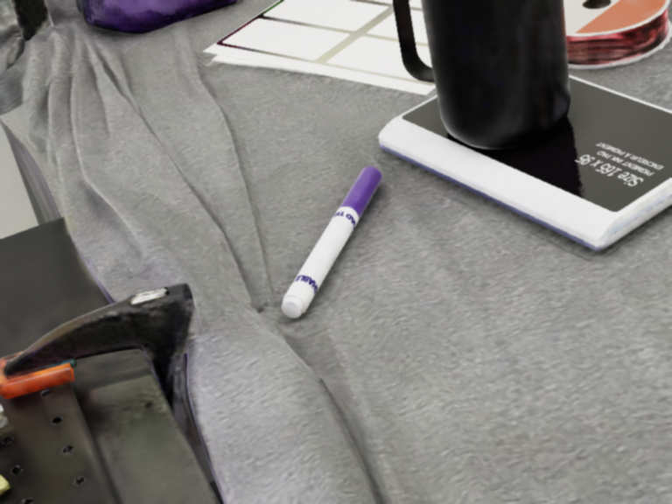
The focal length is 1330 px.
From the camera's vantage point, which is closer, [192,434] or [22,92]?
[192,434]

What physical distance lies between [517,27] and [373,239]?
0.146m

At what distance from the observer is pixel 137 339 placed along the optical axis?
2.280ft

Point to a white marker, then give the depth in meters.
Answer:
[332, 237], 0.760 meters

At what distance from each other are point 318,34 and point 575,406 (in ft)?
1.565

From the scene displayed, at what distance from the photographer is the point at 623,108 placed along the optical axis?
32.14 inches

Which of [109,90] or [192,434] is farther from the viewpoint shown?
[109,90]

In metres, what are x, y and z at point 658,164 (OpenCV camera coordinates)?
(0.183, -0.049, 0.755)

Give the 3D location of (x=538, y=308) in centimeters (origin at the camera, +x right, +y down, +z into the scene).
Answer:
(10.5, 2.9, 69.3)

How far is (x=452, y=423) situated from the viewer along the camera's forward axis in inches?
24.67

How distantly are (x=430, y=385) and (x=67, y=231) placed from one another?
30.1 cm

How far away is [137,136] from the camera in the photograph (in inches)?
36.12

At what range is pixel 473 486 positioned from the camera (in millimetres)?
589

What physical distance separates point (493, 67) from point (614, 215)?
0.113 m

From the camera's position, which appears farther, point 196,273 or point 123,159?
point 123,159

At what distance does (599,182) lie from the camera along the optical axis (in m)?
0.751

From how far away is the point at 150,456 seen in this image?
650 mm

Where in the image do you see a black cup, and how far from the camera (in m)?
[491,94], 0.772 m

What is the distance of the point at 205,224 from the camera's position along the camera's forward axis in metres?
0.793
